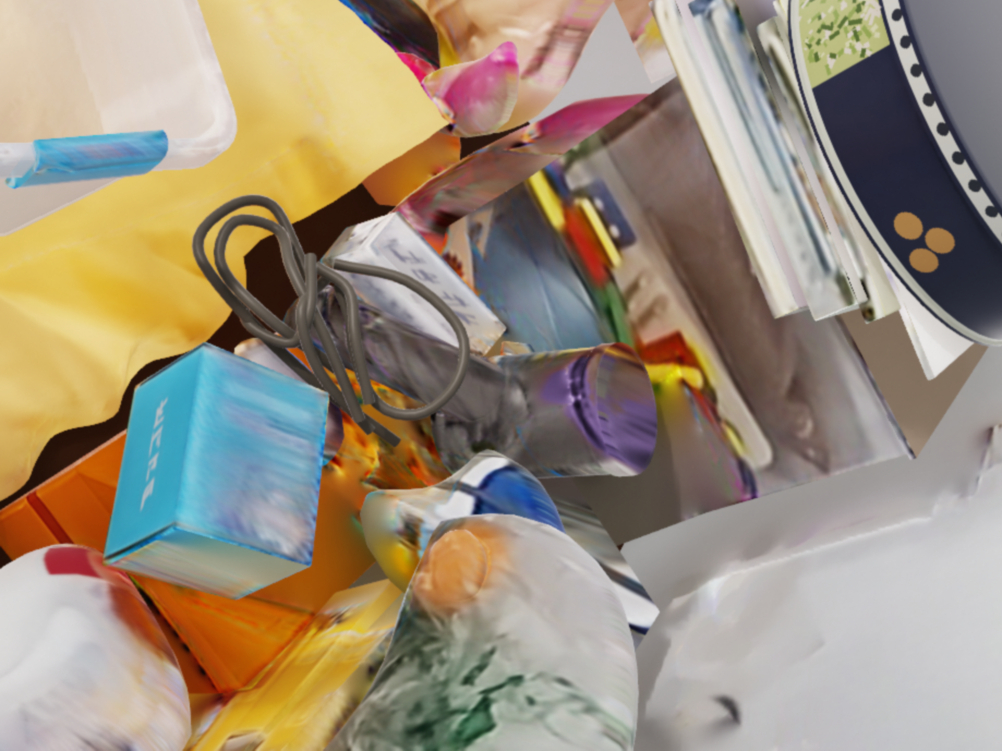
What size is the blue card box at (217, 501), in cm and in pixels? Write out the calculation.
Actual size ≈ 11.3 cm
Endpoints: (201, 591), (245, 358)
Size in the image = √((245 - 201)² + (591 - 358)²) = 237 px
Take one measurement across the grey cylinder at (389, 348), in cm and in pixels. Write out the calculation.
Actual size ≈ 28.6 cm
Endpoints: (201, 271), (652, 455)
Size in the image = √((652 - 201)² + (455 - 271)²) = 487 px
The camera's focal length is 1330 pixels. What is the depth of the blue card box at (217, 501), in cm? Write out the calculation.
Distance = focal length × actual size / size in the image = 1330 × 11.3 / 237 = 63.4 cm
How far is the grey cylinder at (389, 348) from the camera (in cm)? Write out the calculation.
Distance = focal length × actual size / size in the image = 1330 × 28.6 / 487 = 78.1 cm
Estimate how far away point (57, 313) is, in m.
0.746
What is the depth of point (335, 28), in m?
0.886
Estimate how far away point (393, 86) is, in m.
0.883
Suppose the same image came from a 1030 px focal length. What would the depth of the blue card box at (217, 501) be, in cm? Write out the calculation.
Distance = focal length × actual size / size in the image = 1030 × 11.3 / 237 = 49.1 cm
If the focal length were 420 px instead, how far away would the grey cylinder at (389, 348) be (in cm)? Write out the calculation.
Distance = focal length × actual size / size in the image = 420 × 28.6 / 487 = 24.7 cm
